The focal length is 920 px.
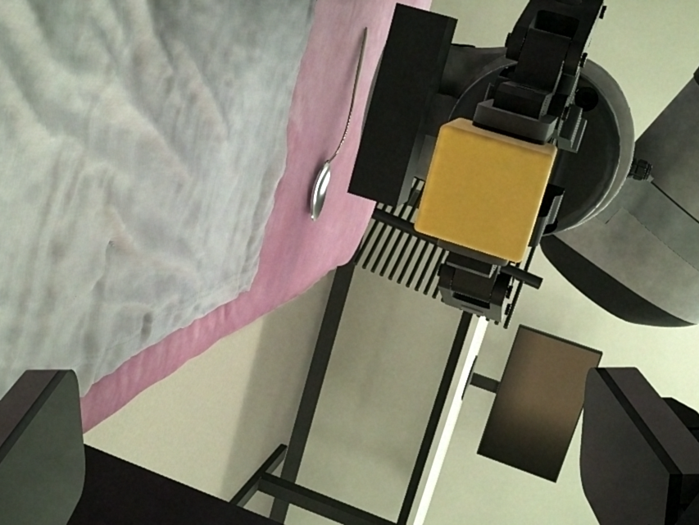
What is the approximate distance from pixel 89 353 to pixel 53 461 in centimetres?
32.4

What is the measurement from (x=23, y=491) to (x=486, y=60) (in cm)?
35.7

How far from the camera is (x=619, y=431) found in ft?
0.425

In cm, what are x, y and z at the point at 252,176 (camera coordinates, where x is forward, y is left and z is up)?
(59.9, 6.3, 5.6)

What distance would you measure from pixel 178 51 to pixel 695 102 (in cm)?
26.5

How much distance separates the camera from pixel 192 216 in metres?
0.520

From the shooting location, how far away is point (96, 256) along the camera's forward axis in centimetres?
42.6

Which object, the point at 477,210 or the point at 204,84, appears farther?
the point at 204,84

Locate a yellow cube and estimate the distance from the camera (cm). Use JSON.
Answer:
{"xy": [485, 176], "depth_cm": 25.3}

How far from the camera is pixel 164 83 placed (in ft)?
1.443

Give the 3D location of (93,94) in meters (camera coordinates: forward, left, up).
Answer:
(0.382, 0.106, 0.070)

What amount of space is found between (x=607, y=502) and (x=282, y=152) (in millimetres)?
508

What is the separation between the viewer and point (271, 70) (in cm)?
57.3

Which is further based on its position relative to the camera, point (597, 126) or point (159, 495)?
point (159, 495)

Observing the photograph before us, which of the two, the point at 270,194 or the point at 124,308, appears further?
the point at 270,194

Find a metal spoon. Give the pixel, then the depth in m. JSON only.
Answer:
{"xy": [319, 200], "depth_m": 0.773}

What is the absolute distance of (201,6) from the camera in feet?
1.483

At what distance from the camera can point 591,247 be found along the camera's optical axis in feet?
1.625

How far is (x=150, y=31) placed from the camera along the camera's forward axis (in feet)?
1.313
